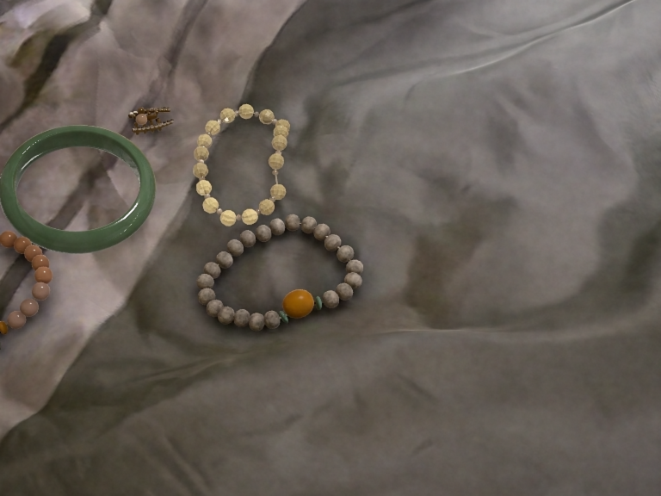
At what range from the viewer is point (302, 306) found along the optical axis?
0.525 m

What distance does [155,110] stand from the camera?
2.019 feet

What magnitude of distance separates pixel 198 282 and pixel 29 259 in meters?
0.079

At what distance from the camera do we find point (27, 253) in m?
0.539

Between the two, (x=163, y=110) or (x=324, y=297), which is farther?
(x=163, y=110)

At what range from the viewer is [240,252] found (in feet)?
1.818

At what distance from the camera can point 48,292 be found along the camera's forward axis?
528 millimetres

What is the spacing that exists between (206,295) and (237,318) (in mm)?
20

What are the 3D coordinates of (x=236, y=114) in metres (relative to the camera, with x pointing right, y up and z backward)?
(-0.049, 0.070, -0.603)

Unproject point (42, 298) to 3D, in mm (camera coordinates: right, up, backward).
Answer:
(-131, -23, -527)

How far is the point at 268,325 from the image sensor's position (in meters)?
0.526

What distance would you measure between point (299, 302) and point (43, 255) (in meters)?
0.122

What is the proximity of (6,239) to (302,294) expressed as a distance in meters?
0.143

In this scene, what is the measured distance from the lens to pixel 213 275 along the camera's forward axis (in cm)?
54.6

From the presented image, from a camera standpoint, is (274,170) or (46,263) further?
(274,170)

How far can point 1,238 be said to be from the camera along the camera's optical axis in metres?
0.548

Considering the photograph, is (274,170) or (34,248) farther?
(274,170)
